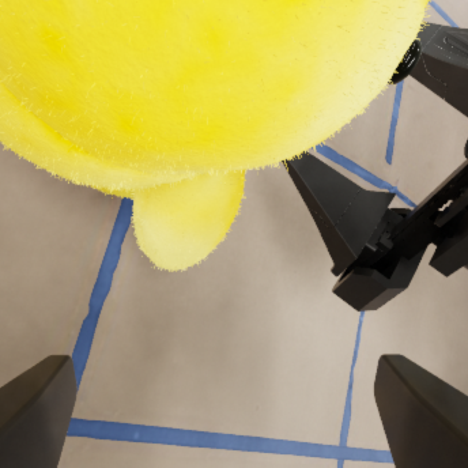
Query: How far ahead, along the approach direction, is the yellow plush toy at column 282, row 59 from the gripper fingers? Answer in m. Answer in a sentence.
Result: The along-axis distance from the fingertips to the yellow plush toy at column 282, row 59 works out to 0.018 m.
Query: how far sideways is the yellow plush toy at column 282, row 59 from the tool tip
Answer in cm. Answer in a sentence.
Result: The left/right displacement of the yellow plush toy at column 282, row 59 relative to the tool tip is 1.0 cm right.
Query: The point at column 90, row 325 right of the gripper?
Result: no
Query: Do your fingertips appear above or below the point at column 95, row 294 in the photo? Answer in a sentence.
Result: In the photo, the fingertips are below the point at column 95, row 294.
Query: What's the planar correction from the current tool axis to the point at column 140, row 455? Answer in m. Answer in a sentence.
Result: The in-plane displacement from the gripper axis to the point at column 140, row 455 amounts to 0.049 m left and 0.194 m down.
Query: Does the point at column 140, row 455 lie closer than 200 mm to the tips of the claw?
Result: no
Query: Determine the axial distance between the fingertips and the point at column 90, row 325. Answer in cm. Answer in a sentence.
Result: To be level with the point at column 90, row 325, the gripper must still advance 14.7 cm.
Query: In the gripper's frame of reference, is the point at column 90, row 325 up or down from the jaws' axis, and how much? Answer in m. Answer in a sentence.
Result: The up/down move of the end effector in its own frame that lines it up with the point at column 90, row 325 is 0.114 m down.
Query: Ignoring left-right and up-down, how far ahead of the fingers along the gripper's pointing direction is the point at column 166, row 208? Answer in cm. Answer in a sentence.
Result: Measured along the approach axis, the fingertips are short of the point at column 166, row 208 by 8.7 cm.
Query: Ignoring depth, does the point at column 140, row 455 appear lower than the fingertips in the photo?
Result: Yes.
